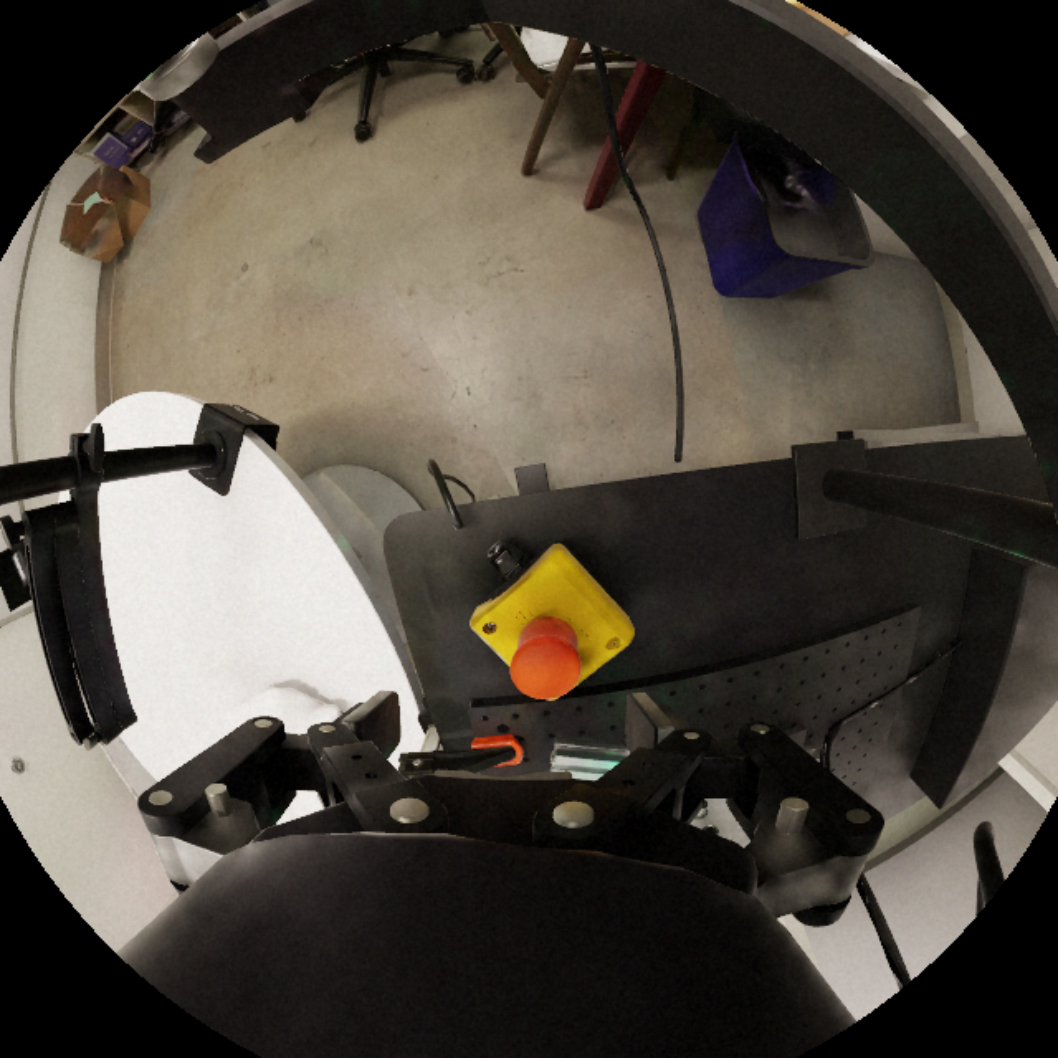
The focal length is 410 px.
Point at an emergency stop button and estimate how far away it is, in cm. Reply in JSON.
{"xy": [557, 635], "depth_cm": 20.7}
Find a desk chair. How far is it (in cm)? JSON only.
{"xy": [468, 75], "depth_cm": 73.2}
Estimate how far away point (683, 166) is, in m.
0.823
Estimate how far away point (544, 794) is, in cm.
6.9
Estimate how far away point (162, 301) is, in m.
0.967
